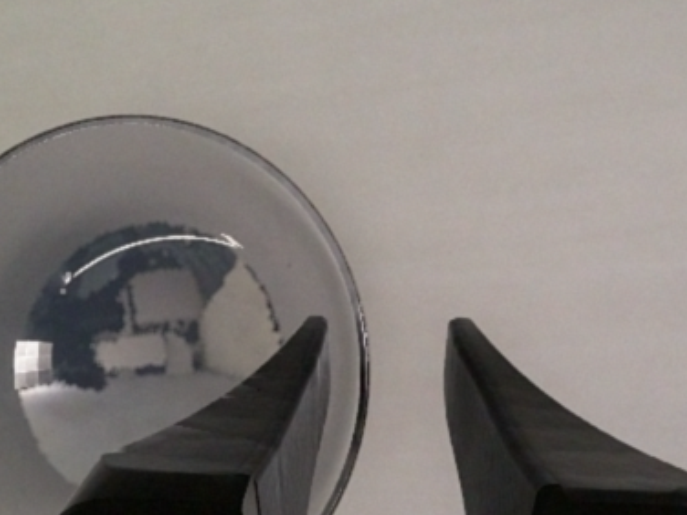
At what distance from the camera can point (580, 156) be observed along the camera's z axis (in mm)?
185

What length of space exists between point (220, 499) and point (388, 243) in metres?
0.148

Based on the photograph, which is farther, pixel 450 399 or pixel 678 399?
pixel 678 399

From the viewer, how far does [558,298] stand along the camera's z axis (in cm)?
18.1

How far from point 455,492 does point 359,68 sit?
6.90 inches

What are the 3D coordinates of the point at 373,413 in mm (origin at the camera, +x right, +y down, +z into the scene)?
(12, 62, 188)

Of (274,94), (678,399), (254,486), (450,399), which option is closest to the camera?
(254,486)

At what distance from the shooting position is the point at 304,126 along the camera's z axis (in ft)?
0.676

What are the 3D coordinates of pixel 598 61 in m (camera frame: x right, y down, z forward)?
(0.102, -0.078, 0.188)

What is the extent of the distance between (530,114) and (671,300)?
0.090 meters

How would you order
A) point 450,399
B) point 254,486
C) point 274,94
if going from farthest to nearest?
point 274,94, point 450,399, point 254,486

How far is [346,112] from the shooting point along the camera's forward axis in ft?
0.668

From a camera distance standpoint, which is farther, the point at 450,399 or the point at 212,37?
the point at 212,37

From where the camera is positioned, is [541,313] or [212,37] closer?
[541,313]

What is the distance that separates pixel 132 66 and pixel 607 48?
202 millimetres

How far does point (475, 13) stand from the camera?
0.199 m

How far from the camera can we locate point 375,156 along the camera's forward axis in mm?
199

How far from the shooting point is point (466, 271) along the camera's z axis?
0.188m

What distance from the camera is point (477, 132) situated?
0.634ft

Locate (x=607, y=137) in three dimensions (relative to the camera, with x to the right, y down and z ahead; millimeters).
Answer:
(104, -47, 184)

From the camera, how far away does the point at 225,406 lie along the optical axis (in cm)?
8.1

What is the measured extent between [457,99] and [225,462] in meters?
0.174

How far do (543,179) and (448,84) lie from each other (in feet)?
0.180
